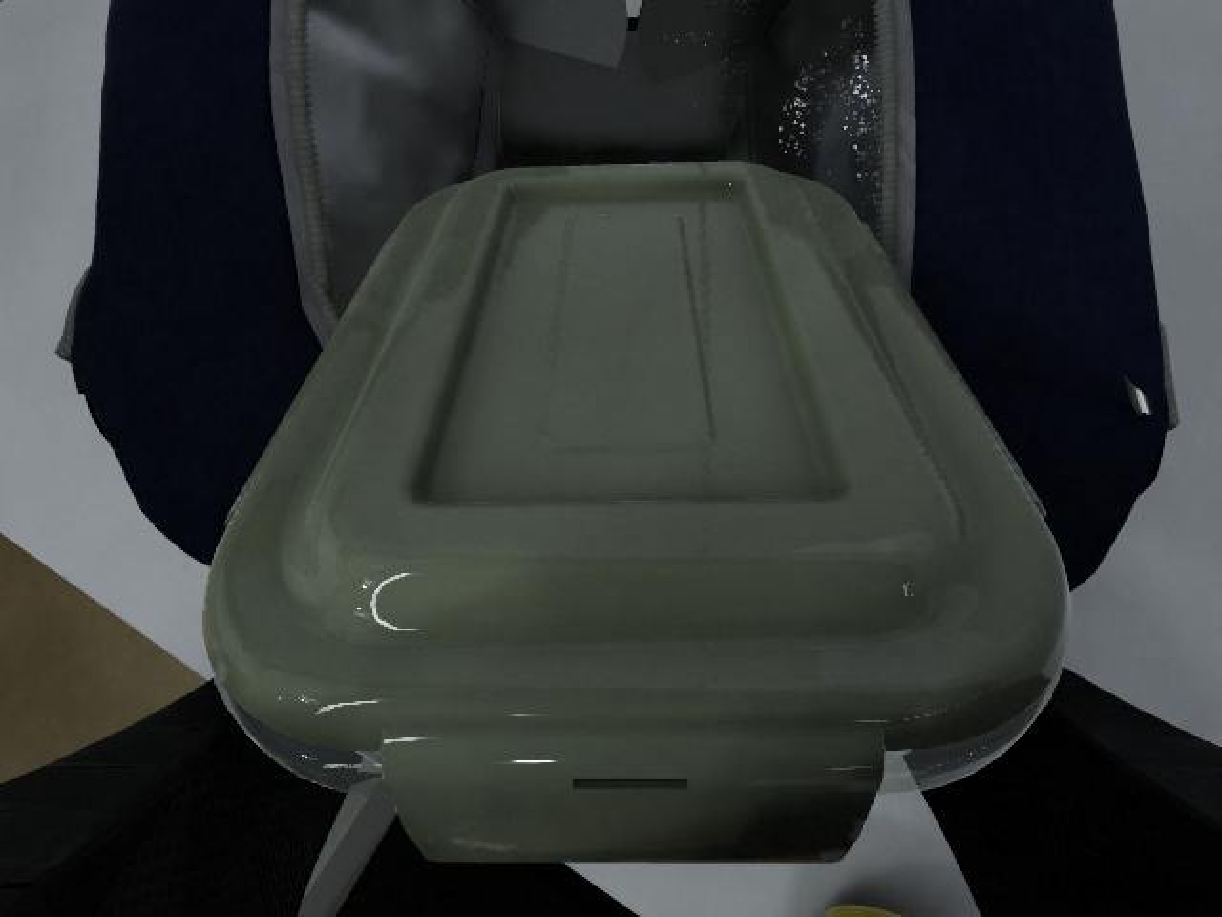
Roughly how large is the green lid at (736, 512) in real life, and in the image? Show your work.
Actual size ≈ 9.8 cm
Opposite edges: (229, 512), (1045, 512)
Size in the image = 1045 - 229 = 816 px
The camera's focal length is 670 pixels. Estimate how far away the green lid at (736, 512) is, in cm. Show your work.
Depth = focal length * actual size / size in the image = 670 * 9.8 / 816 = 8.0 cm
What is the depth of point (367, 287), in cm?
12.5
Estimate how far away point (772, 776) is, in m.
0.063
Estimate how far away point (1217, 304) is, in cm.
33.7
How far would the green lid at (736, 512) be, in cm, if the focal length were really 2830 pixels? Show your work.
Depth = focal length * actual size / size in the image = 2830 * 9.8 / 816 = 34.0 cm
